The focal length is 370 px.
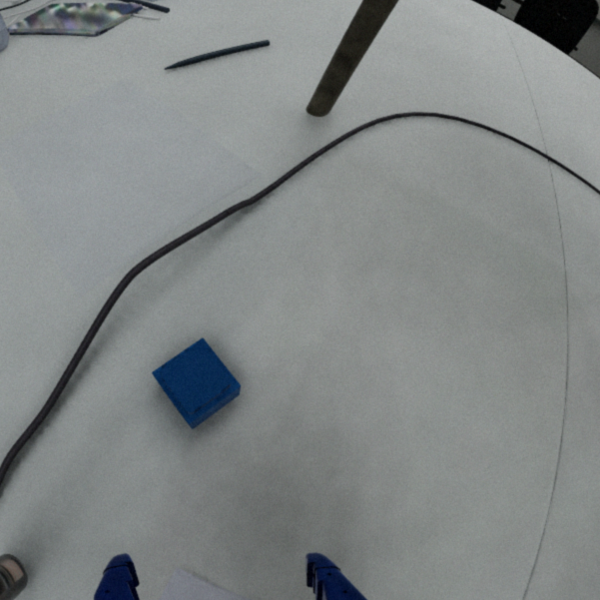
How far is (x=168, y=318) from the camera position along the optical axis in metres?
0.204

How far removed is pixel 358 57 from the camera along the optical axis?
245 mm

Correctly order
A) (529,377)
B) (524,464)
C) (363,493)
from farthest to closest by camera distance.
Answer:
(529,377) → (524,464) → (363,493)

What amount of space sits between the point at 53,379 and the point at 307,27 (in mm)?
531

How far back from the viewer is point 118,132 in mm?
270

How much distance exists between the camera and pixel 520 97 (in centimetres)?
47.4

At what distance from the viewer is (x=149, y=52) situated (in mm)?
344

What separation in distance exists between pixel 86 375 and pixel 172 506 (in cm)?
8.5

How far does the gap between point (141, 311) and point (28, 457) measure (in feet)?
0.356

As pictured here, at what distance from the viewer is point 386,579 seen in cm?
15.7

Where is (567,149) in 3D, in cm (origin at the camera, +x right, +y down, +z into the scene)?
(40.2, -22.1, 42.5)

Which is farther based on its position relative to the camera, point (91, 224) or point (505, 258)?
point (505, 258)

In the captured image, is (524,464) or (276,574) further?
(524,464)

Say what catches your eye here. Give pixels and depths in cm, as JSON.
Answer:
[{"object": "blue block", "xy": [185, 375], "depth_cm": 16.8}, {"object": "black cable", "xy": [87, 340], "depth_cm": 16.9}, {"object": "pen", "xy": [261, 43], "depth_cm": 37.2}]

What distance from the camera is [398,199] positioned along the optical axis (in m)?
0.285

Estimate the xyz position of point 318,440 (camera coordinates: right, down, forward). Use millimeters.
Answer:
(11, 75, 188)

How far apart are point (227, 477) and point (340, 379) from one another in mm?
82

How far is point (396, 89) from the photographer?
0.379m
